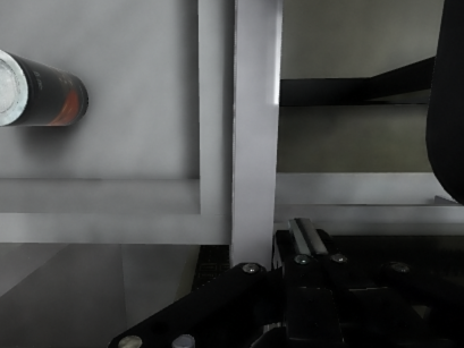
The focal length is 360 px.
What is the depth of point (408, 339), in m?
0.081
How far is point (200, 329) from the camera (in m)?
0.096
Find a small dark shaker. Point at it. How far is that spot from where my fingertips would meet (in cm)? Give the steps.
Where the fingertips would meet: pixel (296, 237), depth ≈ 16.9 cm
Small dark shaker: pixel (68, 93), depth ≈ 24.1 cm
Ahead = object depth - fingertip depth = 24.1 - 16.9 = 7.2 cm
Right of the fingertips ≈ -13.9 cm
Down from the fingertips ≈ -9.5 cm
Distance = √(ahead² + right² + down²) = √(7.2² + (-13.9)² + (-9.5)²) = 18.3 cm
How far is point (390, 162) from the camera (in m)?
0.999
